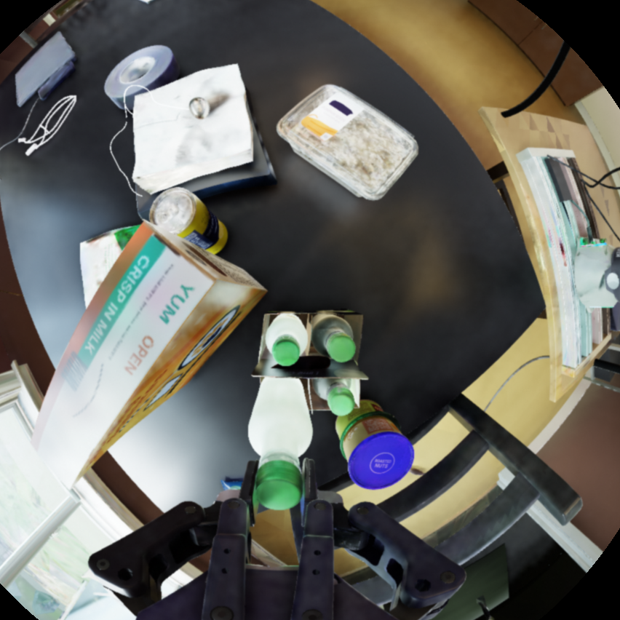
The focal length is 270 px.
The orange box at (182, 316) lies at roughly 10.7 centimetres from the camera.
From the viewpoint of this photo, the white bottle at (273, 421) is 17.1 centimetres away.
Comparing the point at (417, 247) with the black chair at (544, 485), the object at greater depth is the point at (417, 247).
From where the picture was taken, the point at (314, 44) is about 36.8 centimetres away.
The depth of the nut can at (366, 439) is 29.7 centimetres.
